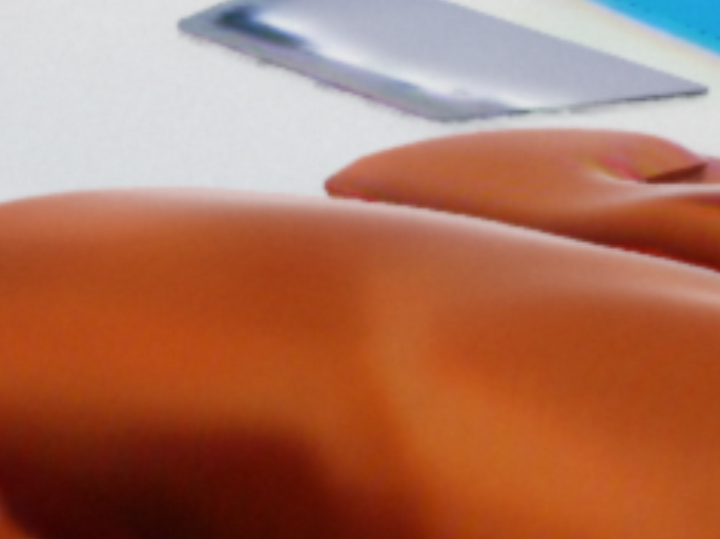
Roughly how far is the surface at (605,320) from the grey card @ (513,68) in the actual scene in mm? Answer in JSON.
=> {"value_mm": 275}
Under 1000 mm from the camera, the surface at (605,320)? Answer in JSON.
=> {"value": true}
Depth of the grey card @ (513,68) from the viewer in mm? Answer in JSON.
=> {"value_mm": 747}
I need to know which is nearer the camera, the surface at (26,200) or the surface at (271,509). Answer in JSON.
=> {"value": "surface at (271,509)"}
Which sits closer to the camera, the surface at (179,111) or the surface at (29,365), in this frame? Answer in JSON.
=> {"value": "surface at (29,365)"}
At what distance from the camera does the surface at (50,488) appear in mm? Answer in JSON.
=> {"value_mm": 500}
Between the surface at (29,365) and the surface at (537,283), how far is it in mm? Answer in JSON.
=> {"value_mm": 73}
